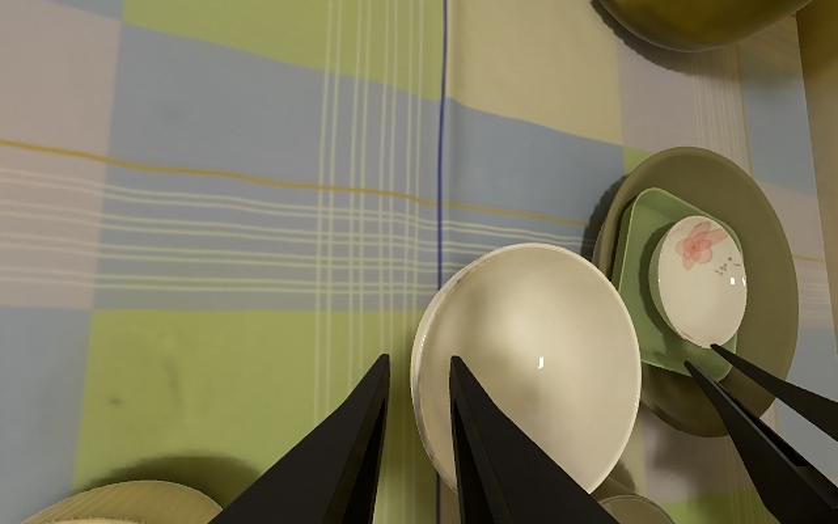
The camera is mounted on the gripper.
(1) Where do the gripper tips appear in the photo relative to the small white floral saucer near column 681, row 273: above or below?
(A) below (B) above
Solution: A
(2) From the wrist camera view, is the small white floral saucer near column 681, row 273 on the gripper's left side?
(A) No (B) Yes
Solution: A
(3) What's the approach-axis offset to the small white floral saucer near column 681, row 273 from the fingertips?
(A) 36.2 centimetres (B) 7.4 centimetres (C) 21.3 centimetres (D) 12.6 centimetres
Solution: D
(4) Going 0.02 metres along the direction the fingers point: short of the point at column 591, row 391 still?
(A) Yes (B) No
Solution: A
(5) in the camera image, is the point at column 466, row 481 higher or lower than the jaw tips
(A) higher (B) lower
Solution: B
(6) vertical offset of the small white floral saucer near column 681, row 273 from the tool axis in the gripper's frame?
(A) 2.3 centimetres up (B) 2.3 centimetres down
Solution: B
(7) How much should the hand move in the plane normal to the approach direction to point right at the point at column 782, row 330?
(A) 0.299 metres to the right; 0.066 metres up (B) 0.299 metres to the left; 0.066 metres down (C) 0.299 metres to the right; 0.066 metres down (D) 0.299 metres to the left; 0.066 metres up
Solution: C
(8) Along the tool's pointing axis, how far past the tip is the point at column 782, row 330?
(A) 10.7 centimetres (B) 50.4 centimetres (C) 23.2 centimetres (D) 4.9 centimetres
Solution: A
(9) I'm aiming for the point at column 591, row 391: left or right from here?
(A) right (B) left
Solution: A
